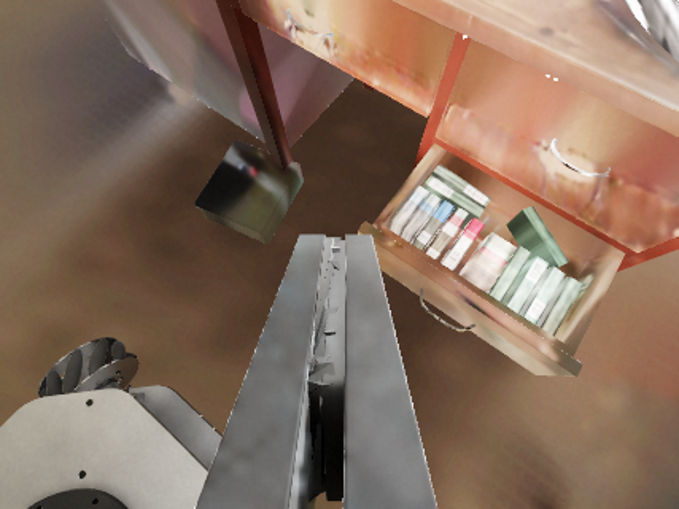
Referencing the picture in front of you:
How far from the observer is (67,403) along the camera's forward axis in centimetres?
61.3

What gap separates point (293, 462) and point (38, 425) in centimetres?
80.9

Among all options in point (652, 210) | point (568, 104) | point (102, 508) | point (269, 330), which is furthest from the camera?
point (102, 508)

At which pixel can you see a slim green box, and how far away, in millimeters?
(519, 226), 519 millimeters

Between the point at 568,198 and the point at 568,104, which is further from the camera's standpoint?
the point at 568,198

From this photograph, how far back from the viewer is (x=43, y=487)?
57.2 cm

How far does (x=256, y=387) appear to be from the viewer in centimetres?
4.3

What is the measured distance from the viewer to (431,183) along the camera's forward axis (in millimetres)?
518

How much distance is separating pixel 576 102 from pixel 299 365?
41.0cm

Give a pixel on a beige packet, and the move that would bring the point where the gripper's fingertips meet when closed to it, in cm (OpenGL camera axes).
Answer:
[482,271], offset (20.0, -1.5, -38.4)

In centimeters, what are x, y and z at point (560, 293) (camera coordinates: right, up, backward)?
(29.9, -5.3, -46.0)

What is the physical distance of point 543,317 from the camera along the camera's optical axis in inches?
18.12

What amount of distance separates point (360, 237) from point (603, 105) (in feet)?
1.211

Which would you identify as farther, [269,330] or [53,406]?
[53,406]

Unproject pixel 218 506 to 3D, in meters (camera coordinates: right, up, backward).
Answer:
(-0.011, -0.022, -0.031)

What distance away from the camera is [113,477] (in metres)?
0.574

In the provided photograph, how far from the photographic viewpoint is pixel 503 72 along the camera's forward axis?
0.358 m

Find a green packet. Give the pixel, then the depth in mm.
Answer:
[458, 199], 508 mm

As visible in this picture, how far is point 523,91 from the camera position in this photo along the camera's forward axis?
1.182 ft

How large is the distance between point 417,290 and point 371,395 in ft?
1.629
